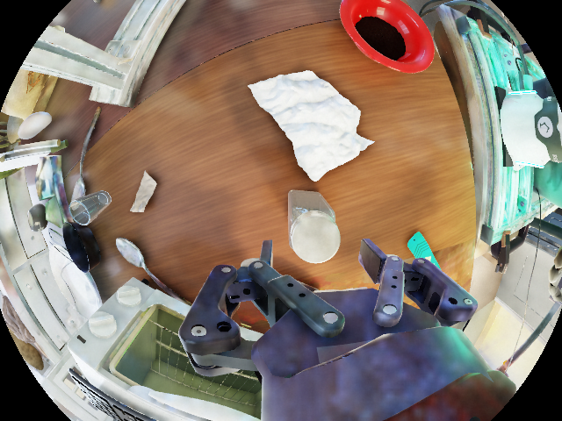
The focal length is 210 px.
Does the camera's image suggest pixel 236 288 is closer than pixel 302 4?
Yes

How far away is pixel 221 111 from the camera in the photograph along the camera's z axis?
0.790ft

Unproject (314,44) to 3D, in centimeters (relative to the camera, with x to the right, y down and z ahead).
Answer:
(4.7, -23.0, 21.5)

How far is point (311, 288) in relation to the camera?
29.2cm

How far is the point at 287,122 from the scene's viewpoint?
23.4 cm

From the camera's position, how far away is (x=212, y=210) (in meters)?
0.275

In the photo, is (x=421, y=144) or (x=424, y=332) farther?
(x=421, y=144)

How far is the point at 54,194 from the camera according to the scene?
0.241 metres

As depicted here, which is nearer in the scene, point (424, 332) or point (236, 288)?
point (424, 332)

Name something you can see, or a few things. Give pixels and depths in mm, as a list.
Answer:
- red bowl (378, 35): 195 mm
- white crumpled paper towel (312, 106): 224 mm
- clear cup (94, 203): 223 mm

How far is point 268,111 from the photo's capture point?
0.235 meters

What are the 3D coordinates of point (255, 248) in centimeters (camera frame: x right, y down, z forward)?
(-3.7, 5.5, 28.9)

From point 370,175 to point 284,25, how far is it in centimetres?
25.0

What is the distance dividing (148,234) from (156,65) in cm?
27.0

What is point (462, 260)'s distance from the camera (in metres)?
0.306

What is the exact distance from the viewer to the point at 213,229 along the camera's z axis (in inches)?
11.09

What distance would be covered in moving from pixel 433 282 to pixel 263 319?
0.992 feet

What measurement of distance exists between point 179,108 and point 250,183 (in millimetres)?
150
